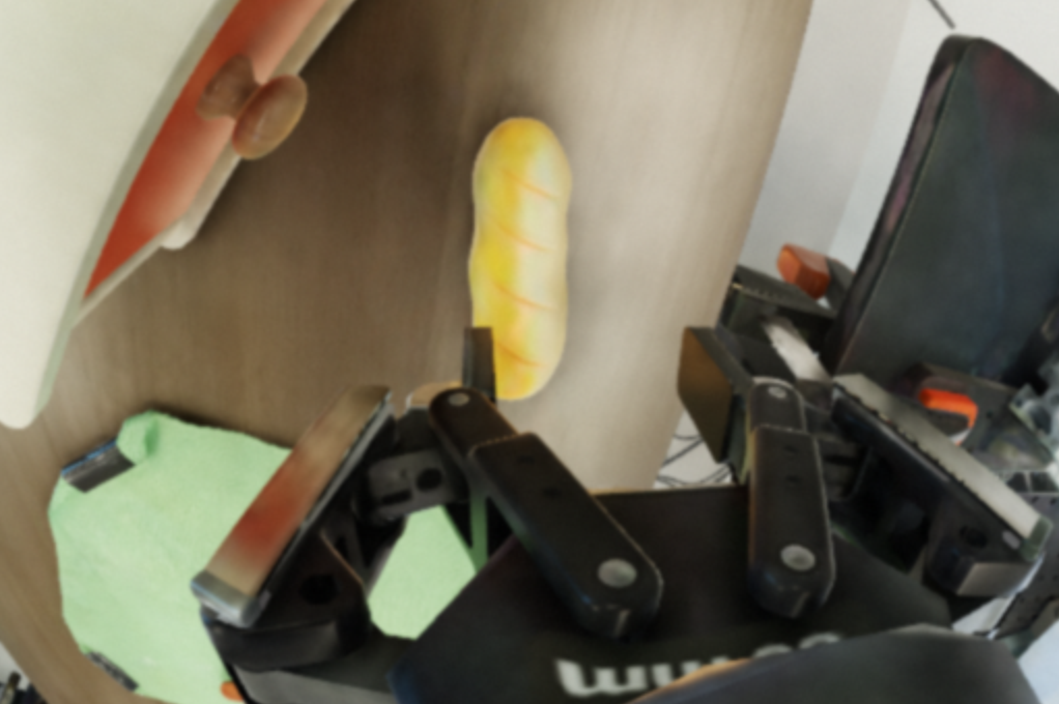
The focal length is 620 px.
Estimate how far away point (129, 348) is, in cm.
21.8
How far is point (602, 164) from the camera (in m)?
0.187
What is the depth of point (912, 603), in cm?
7.5
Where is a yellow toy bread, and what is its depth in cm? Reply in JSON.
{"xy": [525, 199], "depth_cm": 17.0}
